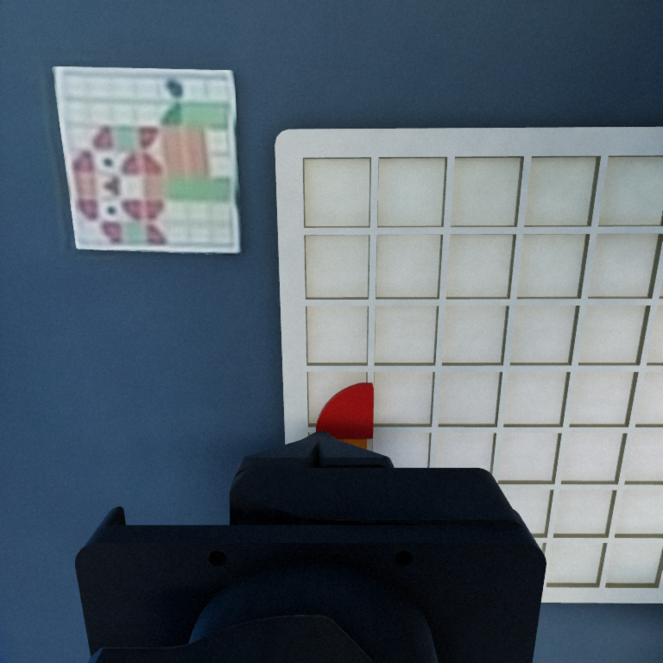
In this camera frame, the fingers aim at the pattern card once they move up.
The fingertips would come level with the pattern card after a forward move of 6mm.
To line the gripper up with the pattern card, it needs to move 54mm to the left.
